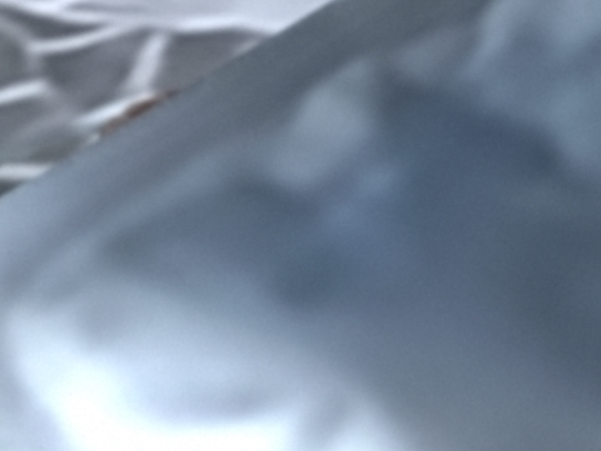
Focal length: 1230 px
The estimated depth of the spot at (97, 351) from the camera is 107 millimetres.
In camera coordinates, the spot at (527, 414) has a depth of 106 millimetres.
The spot at (514, 234) lies at roughly 119 millimetres from the camera.
From the look of it, the spot at (434, 388) is 107 millimetres from the camera.
The segment joining the spot at (514, 234) and the spot at (97, 351) has a length of 41 millimetres.
Of the two, the spot at (471, 93) and the spot at (124, 363), the one nearest the camera is the spot at (124, 363).
The estimated depth of the spot at (571, 390) from the camera is 109 millimetres.
